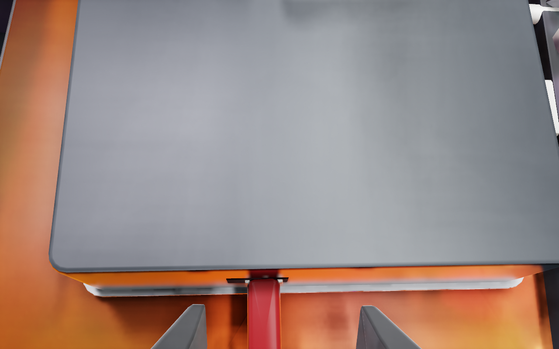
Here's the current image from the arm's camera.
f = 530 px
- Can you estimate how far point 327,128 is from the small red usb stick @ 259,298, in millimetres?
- 38mm
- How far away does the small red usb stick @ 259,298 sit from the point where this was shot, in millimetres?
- 107mm
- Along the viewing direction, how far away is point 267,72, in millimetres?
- 113mm
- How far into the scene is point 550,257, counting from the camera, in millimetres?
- 102mm
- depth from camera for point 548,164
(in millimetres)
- 108mm
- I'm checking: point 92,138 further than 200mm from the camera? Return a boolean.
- false
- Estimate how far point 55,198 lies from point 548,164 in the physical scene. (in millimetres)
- 99mm
